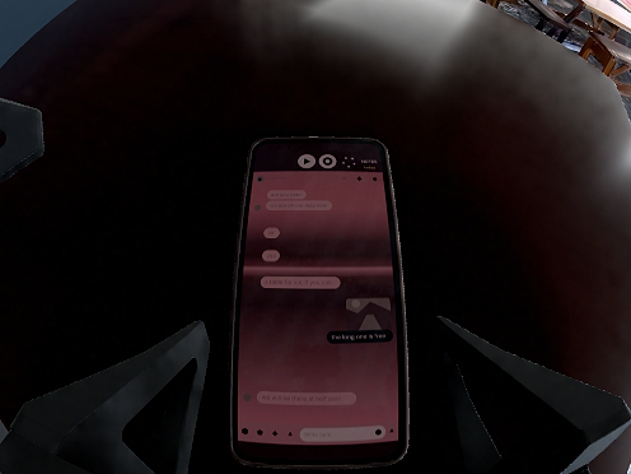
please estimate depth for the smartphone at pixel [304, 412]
~4.3 inches
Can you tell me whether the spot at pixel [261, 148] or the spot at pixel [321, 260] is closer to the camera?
the spot at pixel [321, 260]
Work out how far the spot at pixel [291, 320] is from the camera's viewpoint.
~4.9 inches
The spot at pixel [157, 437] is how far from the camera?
~3.1 inches
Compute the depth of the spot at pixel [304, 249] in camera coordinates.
~5.3 inches
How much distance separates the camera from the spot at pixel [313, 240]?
~5.4 inches
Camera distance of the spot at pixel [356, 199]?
~5.7 inches
